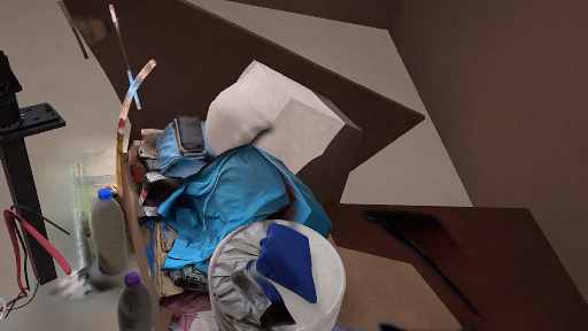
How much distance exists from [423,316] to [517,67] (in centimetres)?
112.8

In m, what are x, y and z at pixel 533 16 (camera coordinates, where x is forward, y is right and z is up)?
(1.642, 0.907, 0.563)

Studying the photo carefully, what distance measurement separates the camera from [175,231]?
1138 mm

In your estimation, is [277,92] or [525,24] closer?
[277,92]

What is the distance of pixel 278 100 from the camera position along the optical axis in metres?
1.117

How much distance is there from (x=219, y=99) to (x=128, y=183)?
37.8 centimetres

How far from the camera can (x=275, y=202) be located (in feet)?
3.165

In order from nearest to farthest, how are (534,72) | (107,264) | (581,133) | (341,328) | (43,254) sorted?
(341,328) < (43,254) < (107,264) < (581,133) < (534,72)

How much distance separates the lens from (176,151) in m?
1.192

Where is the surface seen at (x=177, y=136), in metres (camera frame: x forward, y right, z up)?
(1.218, -0.328, 0.082)

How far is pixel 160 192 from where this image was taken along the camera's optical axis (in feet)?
3.809

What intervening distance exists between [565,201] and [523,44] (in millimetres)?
673

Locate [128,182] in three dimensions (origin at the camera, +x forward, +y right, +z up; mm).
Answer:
(1262, -483, -48)

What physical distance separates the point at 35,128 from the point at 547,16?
5.451ft

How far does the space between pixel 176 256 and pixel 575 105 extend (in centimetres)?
128.2

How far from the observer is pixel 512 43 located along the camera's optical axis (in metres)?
1.753

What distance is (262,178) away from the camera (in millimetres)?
1040

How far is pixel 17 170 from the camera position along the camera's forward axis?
3.172ft

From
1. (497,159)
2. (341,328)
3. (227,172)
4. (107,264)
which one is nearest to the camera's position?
(341,328)

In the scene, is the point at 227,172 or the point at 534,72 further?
the point at 534,72

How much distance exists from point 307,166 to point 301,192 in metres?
0.189

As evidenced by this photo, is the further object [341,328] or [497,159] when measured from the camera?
[497,159]

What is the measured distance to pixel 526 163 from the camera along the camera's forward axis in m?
1.561
